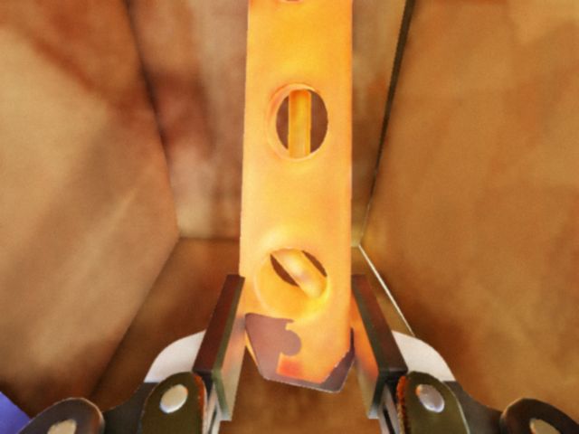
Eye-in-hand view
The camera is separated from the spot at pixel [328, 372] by 7.9 cm.
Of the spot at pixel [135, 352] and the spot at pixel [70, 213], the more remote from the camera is the spot at pixel [135, 352].
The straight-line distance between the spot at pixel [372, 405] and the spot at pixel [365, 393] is 0.6 cm.
